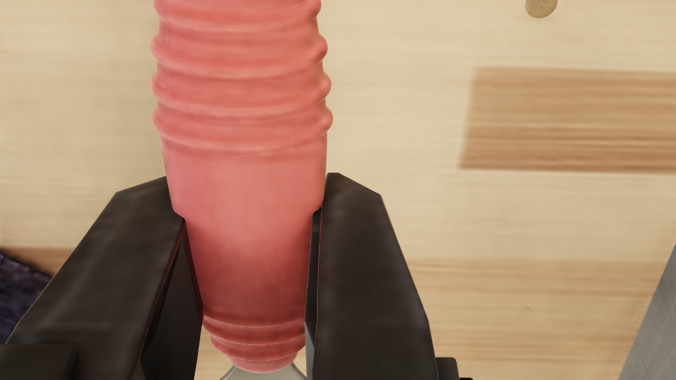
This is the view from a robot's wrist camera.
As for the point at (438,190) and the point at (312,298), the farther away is the point at (438,190).
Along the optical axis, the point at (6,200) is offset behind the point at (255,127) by 100 mm.
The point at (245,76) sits 86 mm from the camera.
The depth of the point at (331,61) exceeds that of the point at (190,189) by 69 mm.
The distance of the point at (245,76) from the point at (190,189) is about 20 mm.
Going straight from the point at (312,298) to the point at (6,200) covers 134 mm.
